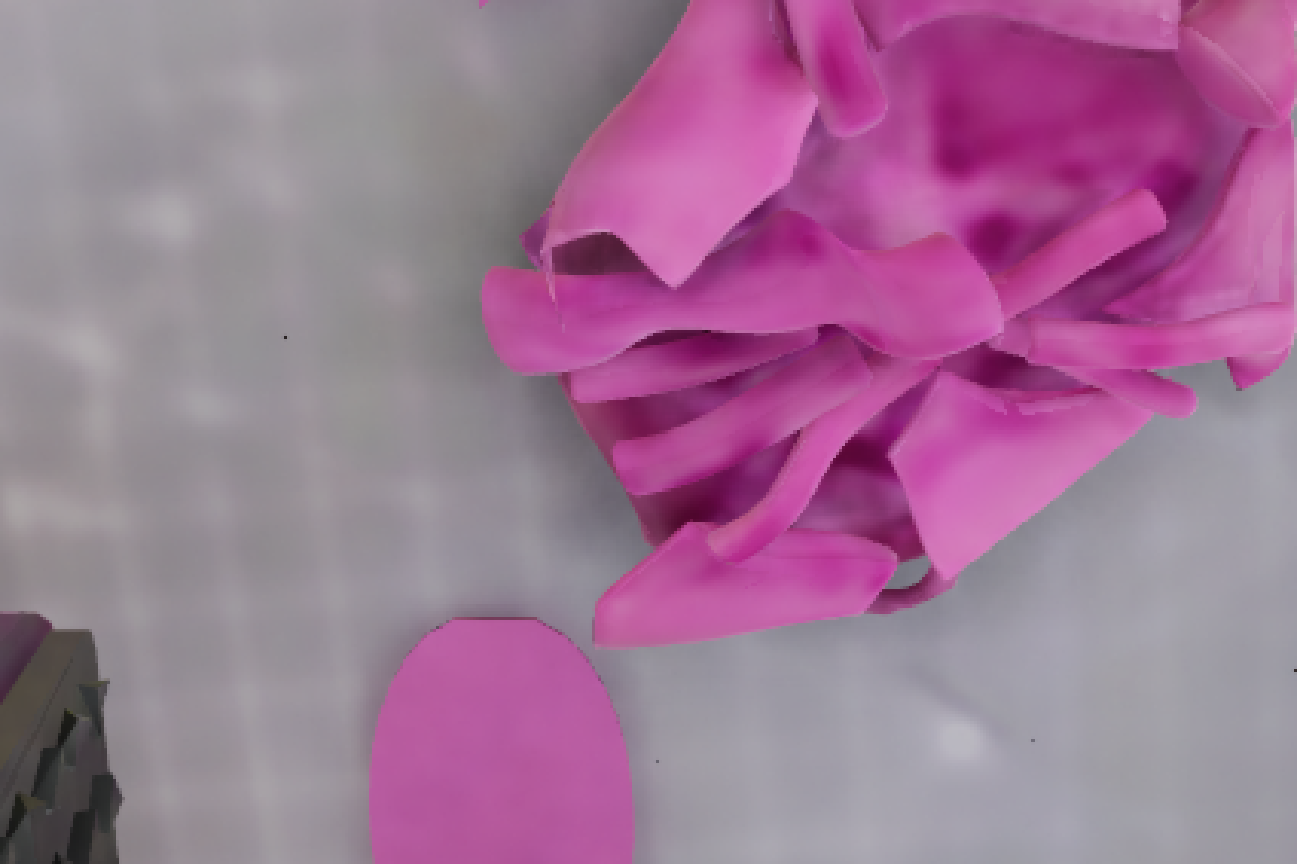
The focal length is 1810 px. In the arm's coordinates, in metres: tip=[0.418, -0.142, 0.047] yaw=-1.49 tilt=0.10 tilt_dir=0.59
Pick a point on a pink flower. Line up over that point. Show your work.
Pink flower: pixel (859, 199)
Going straight down, the gripper lands at: (780, 573)
Offset right in the image ~ 0.005 m
Offset up in the image ~ 0.029 m
Image right, in the arm's axes = (cos(yaw), sin(yaw)) = (cos(-1.49), sin(-1.49)) = (0.081, -0.997)
Image up, in the arm's axes = (-sin(yaw), cos(yaw)) = (0.997, 0.081)
Move = offset right * image right + offset up * image up = 0.005 * (0.081, -0.997) + 0.029 * (0.997, 0.081) = (0.029, -0.003) m
Target = tip + move = (0.418, -0.142) + (0.029, -0.003) = (0.447, -0.145) m
Length of the move = sqrt(0.029**2 + (-0.003)**2) = 0.029 m
Already lined up (within 0.02 m)? 0.029 >= 0.02, so no
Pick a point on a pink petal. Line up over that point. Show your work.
Pink petal: pixel (523, 847)
Going straight down, the gripper lands at: (780, 573)
Offset right in the image ~ -0.023 m
Offset up in the image ~ -0.039 m
Image right, in the arm's axes = (cos(yaw), sin(yaw)) = (cos(-1.49), sin(-1.49)) = (0.081, -0.997)
Image up, in the arm's axes = (-sin(yaw), cos(yaw)) = (0.997, 0.081)
Move = offset right * image right + offset up * image up = -0.023 * (0.081, -0.997) + (-0.039) * (0.997, 0.081) = (-0.041, 0.020) m
Target = tip + move = (0.418, -0.142) + (-0.041, 0.020) = (0.377, -0.122) m
Length of the move = sqrt((-0.041)**2 + 0.020**2) = 0.046 m
Already lined up (within 0.02 m)? 0.046 >= 0.02, so no
